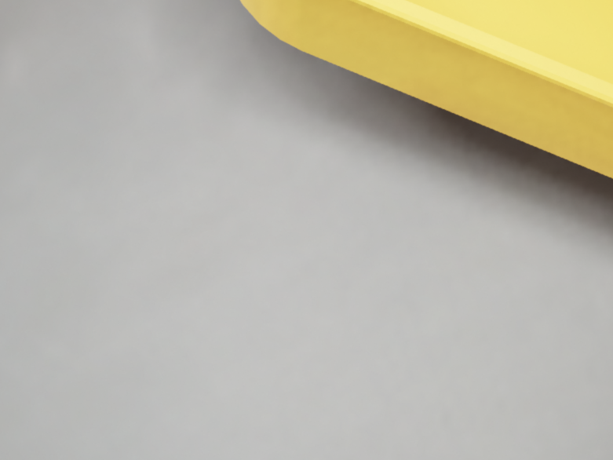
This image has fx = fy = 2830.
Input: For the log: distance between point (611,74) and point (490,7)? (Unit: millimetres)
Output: 39 millimeters
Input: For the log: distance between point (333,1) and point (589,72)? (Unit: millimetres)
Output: 88 millimeters
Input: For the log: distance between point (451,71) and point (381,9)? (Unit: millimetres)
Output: 36 millimeters
